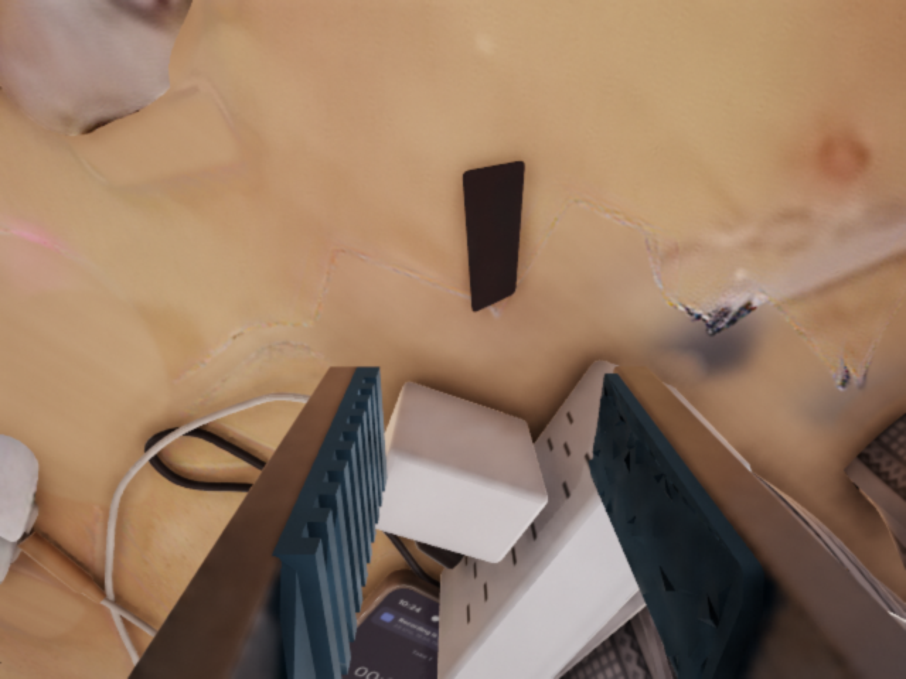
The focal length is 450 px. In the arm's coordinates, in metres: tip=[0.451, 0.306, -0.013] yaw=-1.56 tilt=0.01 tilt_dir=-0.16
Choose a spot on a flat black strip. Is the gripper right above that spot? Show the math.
Flat black strip: at (486, 272)
Going straight down, the gripper lands at: (469, 295)
Offset right in the picture ≈ 0.006 m
Offset up in the picture ≈ 0.009 m
Picture right, in the arm's axes = (cos(yaw), sin(yaw)) = (cos(-1.56), sin(-1.56)) = (0.011, -1.000)
Picture up, in the arm's axes = (-sin(yaw), cos(yaw)) = (1.000, 0.011)
Move = offset right · picture right + offset up · picture up = 0.006 · (0.011, -1.000) + 0.009 · (1.000, 0.011) = (0.009, -0.006) m
Goal = tip + move = (0.451, 0.306) + (0.009, -0.006) = (0.460, 0.300) m
Distance to move = √(0.009² + (-0.006)²) = 0.011 m
Lined up (within 0.02 m)? 0.011 < 0.02, so yes
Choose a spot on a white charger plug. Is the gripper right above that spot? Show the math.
White charger plug: at (452, 502)
Going straight down, the gripper lands at: (469, 295)
Offset right in the picture ≈ -0.007 m
Offset up in the picture ≈ -0.053 m
Picture right, in the arm's axes = (cos(yaw), sin(yaw)) = (cos(-1.56), sin(-1.56)) = (0.011, -1.000)
Picture up, in the arm's axes = (-sin(yaw), cos(yaw)) = (1.000, 0.011)
Move = offset right · picture right + offset up · picture up = -0.007 · (0.011, -1.000) + (-0.053) · (1.000, 0.011) = (-0.053, 0.006) m
Goal = tip + move = (0.451, 0.306) + (-0.053, 0.006) = (0.398, 0.312) m
Distance to move = √((-0.053)² + 0.006²) = 0.053 m
Lined up (within 0.02 m)? 0.053 ≥ 0.02, so no
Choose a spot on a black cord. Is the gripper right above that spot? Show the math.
Black cord: at (230, 485)
Going straight down, the gripper lands at: (469, 295)
Offset right in the picture ≈ -0.100 m
Offset up in the picture ≈ -0.083 m
Picture right, in the arm's axes = (cos(yaw), sin(yaw)) = (cos(-1.56), sin(-1.56)) = (0.011, -1.000)
Picture up, in the arm's axes = (-sin(yaw), cos(yaw)) = (1.000, 0.011)
Move = offset right · picture right + offset up · picture up = -0.100 · (0.011, -1.000) + (-0.083) · (1.000, 0.011) = (-0.084, 0.099) m
Goal = tip + move = (0.451, 0.306) + (-0.084, 0.099) = (0.367, 0.405) m
Distance to move = √((-0.084)² + 0.099²) = 0.130 m
Lined up (within 0.02 m)? 0.130 ≥ 0.02, so no
